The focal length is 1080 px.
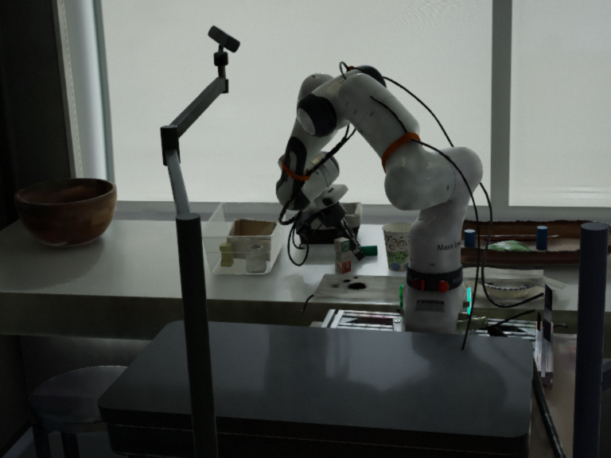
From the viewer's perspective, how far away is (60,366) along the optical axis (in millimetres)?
3609

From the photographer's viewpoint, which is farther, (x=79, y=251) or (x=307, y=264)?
(x=79, y=251)

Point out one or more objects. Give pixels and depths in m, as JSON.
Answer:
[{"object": "stained white paper towel", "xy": [380, 289], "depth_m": 2.714}, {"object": "white paper strip", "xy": [500, 275], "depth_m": 2.648}]

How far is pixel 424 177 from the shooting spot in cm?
217.2

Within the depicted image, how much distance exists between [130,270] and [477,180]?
108.7 centimetres

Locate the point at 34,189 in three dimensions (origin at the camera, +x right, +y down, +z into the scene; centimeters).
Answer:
(-82.4, -12.0, 327.7)

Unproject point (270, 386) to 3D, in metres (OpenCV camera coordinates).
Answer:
(-0.062, 0.282, 1.927)

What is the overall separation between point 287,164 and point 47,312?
2.447 feet

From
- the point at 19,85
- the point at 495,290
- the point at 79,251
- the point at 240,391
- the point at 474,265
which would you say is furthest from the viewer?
the point at 19,85

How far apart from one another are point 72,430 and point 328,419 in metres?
1.253

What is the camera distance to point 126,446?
191.7 centimetres

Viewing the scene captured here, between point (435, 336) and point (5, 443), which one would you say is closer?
point (435, 336)

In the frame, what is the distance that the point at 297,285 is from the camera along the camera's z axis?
9.095 feet

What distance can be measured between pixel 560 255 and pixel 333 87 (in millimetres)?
803

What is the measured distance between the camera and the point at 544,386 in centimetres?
215.4

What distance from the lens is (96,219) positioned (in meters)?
3.124

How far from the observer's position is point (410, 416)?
5.898 feet

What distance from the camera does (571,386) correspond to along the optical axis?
2153 mm
